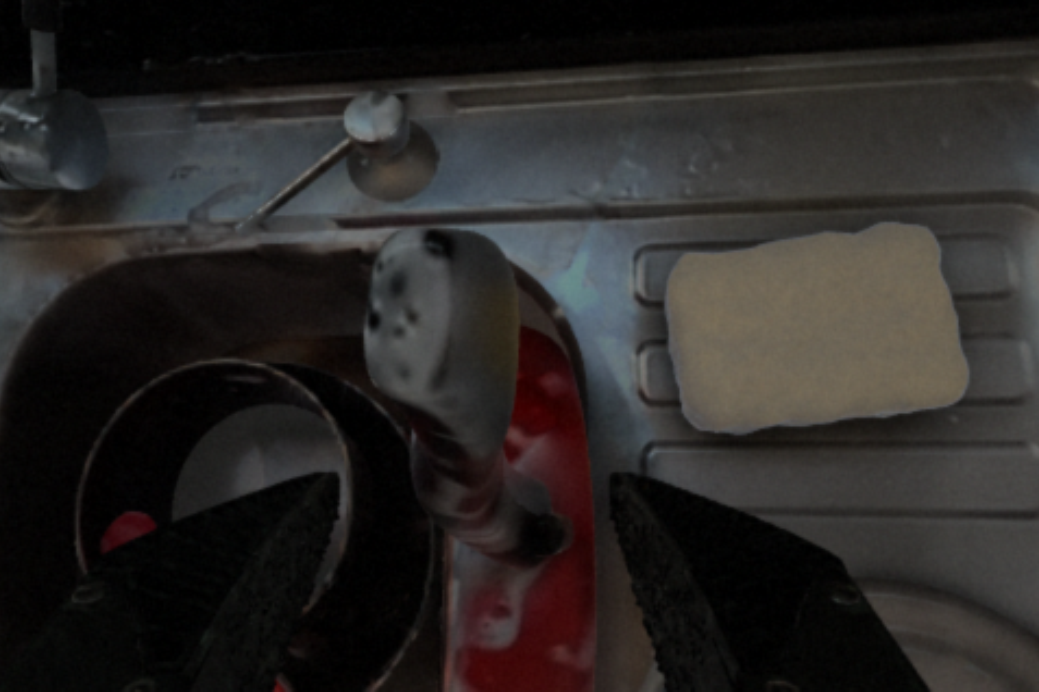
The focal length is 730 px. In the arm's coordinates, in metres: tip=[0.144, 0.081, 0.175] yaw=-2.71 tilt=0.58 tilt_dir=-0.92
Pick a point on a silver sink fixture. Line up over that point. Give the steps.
Silver sink fixture: at (380, 114)
Where the gripper would land: (515, 487)
Gap right in the image ~ -0.061 m
Gap up in the image ~ 0.159 m
Image right, in the arm's axes = (cos(yaw), sin(yaw)) = (cos(-2.71), sin(-2.71)) = (-0.908, -0.418)
Image up, in the arm's axes = (-sin(yaw), cos(yaw)) = (0.418, -0.908)
Move = gap right * image right + gap up * image up = -0.061 * (-0.908, -0.418) + 0.159 * (0.418, -0.908) = (0.122, -0.119) m
Goal = tip + move = (0.144, 0.081) + (0.122, -0.119) = (0.266, -0.038) m
Length of the move = sqrt(0.122**2 + (-0.119)**2) = 0.170 m
Lined up before moving (within 0.02 m)? 0.170 >= 0.02, so no
